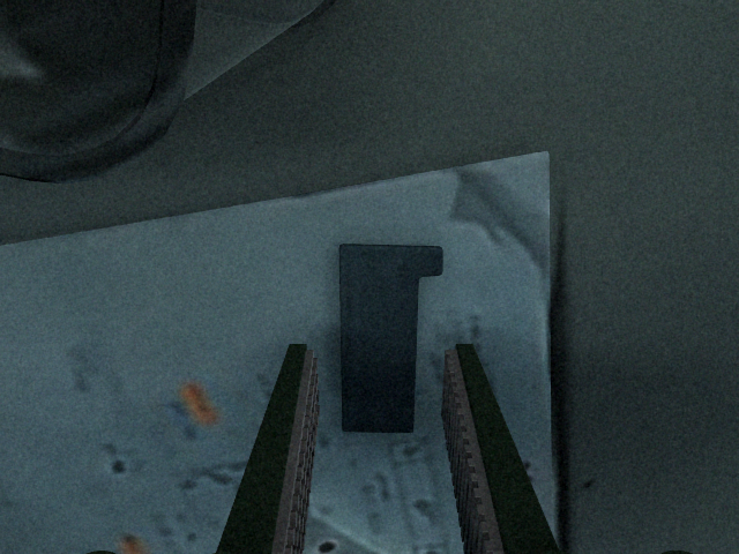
Input: Depth-wise, the point at column 99, row 251 or the point at column 217, row 529: which comes first?
Output: the point at column 99, row 251
Input: Given the point at column 417, row 356 and the point at column 498, row 514, return the one farther from the camera.
Output: the point at column 417, row 356
Input: What is the depth value of the flat blue-grey plate at pixel column 371, row 405 (cm)?
Output: about 19.5 cm
Input: Where along the depth axis is the point at column 214, row 233, counting from the camera (cm)?
Output: about 17.4 cm
Input: So how far away from us is the point at column 61, row 301 in this picture (cm)?
Output: about 18.3 cm
Input: What is the distance between the camera and the point at column 53, row 240 (cm)?
Output: about 17.5 cm
Input: Estimate, in the real 3D scene, the distance from the point at column 214, row 233 to the flat blue-grey plate at pixel column 371, row 405. In cm, please.
Output: about 7.1 cm
